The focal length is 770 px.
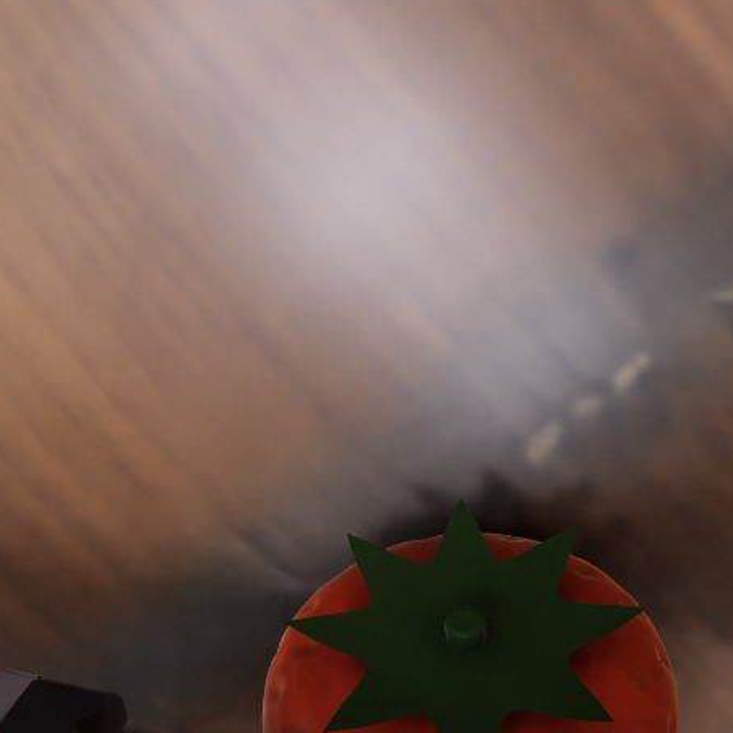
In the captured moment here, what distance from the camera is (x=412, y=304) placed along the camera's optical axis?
0.087 m

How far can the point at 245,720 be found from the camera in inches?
4.34

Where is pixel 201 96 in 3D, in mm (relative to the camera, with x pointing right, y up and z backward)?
(-19, 30, -83)

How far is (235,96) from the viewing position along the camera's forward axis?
0.082 meters

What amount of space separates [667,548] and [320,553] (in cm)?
4.5

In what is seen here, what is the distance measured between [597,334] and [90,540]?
7.3 cm

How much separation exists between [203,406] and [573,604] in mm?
49

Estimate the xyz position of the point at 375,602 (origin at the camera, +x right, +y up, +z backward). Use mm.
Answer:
(0, -23, -73)

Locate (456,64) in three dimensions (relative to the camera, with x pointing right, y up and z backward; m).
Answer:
(0.009, 0.033, -0.078)

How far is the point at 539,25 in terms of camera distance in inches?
3.00

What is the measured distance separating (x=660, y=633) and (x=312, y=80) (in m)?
0.085

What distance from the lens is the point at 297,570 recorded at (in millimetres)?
100

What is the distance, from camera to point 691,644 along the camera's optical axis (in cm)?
9.8

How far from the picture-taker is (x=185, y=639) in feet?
0.349

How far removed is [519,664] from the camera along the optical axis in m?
0.065

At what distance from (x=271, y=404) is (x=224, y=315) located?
1.2 cm

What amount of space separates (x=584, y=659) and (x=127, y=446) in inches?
2.41

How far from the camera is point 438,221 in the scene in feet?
0.276
